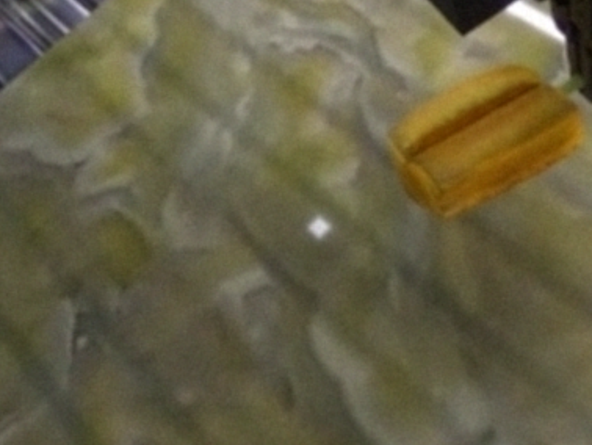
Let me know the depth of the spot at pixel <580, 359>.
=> about 34.3 cm
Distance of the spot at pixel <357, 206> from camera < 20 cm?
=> no
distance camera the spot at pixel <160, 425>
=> about 39.1 cm
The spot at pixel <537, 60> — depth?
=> about 41.6 cm
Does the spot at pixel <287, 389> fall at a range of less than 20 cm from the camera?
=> no
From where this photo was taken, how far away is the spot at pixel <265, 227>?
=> about 42.1 cm
